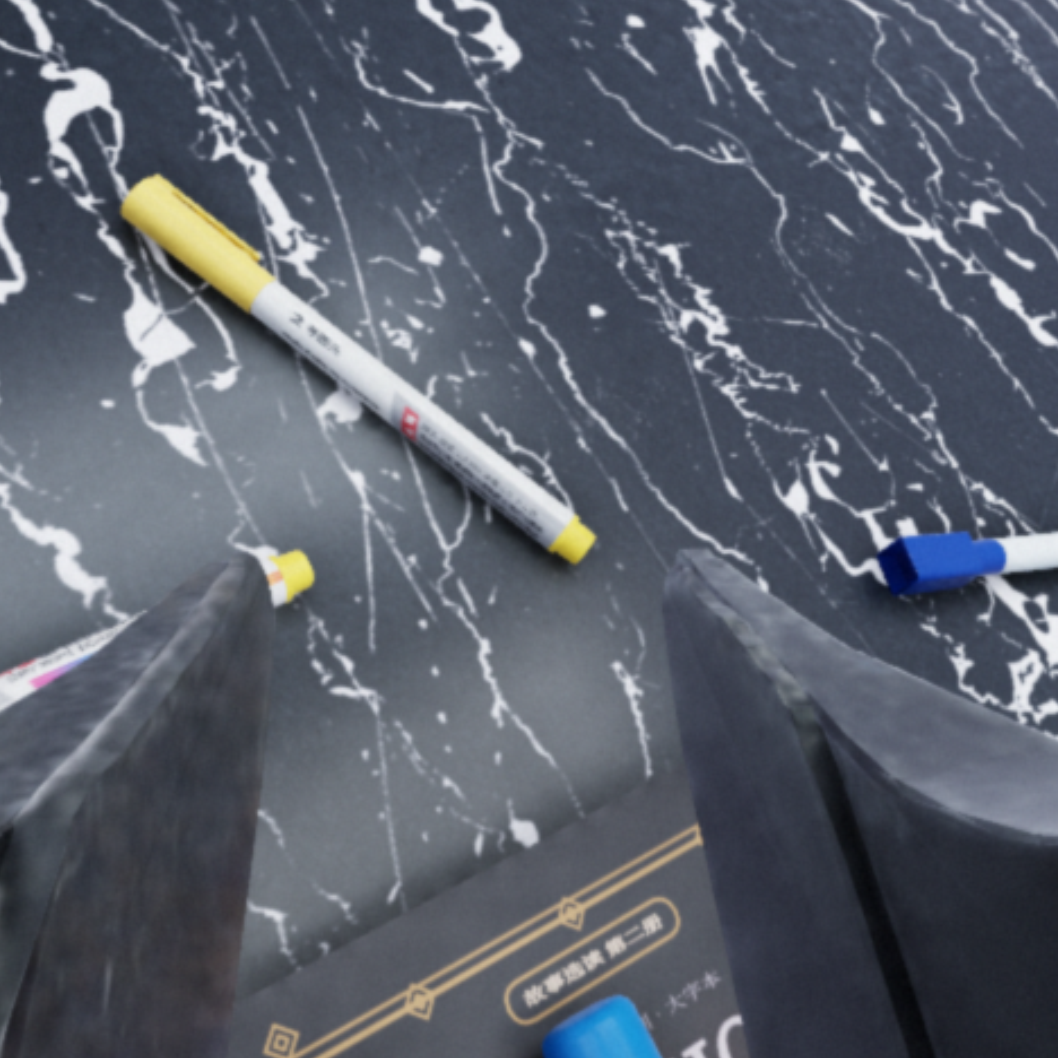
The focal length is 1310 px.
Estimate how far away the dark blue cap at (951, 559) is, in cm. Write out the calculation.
Real span: about 3.5 cm
Edge pixels: (879, 568), (1005, 553)
Span in the image = sqrt((1005 - 879)^2 + (568 - 553)^2) = 127 px
Depth = focal length * real span / span in the image = 1310 * 3.5 / 127 = 36.1 cm
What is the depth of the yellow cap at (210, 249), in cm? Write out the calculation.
Real span: about 4.0 cm
Edge pixels: (133, 190), (261, 289)
Span in the image = sqrt((261 - 133)^2 + (289 - 190)^2) = 162 px
Depth = focal length * real span / span in the image = 1310 * 4.0 / 162 = 32.3 cm
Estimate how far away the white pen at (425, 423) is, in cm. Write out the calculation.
Real span: about 10.0 cm
Edge pixels: (260, 292), (586, 551)
Span in the image = sqrt((586 - 260)^2 + (551 - 292)^2) = 416 px
Depth = focal length * real span / span in the image = 1310 * 10.0 / 416 = 31.5 cm
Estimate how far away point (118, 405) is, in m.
0.301
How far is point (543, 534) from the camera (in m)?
0.312
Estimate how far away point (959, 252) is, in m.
0.429
